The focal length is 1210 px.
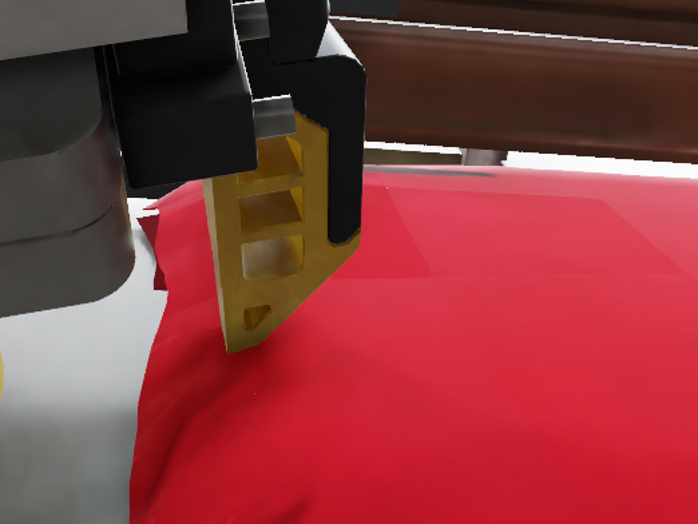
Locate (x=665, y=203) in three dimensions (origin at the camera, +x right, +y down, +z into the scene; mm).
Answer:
(87, -16, 334)

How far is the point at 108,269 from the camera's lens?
0.427 feet

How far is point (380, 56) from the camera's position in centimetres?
78.0

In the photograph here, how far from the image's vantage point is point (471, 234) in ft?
0.957

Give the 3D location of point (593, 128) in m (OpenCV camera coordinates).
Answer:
(0.161, -0.087, 0.812)

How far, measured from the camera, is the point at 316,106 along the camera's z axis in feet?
0.631

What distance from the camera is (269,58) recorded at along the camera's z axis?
18.5 centimetres

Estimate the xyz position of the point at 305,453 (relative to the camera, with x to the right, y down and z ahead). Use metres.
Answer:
(-0.007, 0.030, 0.186)

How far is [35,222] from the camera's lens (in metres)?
0.121

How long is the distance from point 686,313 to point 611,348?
0.028m

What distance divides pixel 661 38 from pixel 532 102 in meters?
0.100

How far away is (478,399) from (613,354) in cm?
3.6

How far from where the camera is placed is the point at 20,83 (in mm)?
122

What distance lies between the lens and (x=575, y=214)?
31.3 centimetres

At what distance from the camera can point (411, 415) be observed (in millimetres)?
199

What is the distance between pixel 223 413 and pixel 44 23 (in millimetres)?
101
